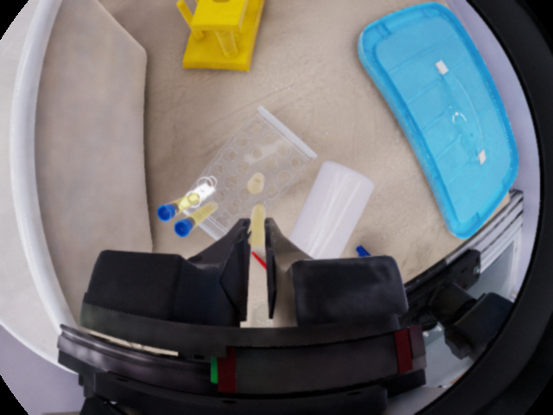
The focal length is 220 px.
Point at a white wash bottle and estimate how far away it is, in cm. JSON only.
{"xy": [325, 202], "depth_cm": 19.7}
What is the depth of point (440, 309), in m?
0.232
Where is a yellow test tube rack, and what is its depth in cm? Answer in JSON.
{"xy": [227, 40], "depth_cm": 15.8}
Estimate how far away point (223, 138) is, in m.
0.230
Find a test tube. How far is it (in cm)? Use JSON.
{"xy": [258, 220], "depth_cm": 14.9}
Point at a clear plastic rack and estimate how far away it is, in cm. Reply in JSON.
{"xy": [258, 163], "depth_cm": 20.5}
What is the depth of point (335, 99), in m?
0.224
